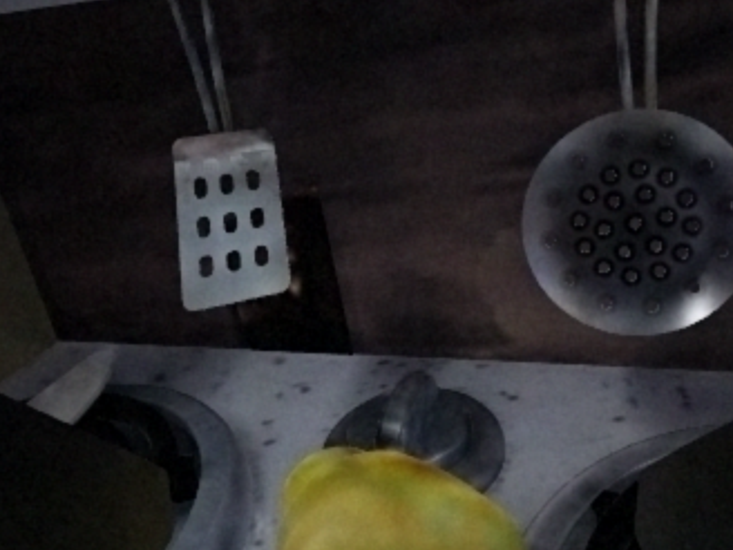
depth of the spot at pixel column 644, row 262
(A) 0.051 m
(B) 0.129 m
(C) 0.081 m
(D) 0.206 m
(B)
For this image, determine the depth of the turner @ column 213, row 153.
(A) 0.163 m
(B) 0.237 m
(A)
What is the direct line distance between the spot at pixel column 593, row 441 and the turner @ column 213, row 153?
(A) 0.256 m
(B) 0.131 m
(B)
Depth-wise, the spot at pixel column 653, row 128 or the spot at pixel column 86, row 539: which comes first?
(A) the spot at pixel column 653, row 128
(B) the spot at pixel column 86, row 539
(B)
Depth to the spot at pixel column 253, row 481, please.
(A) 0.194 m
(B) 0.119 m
(A)
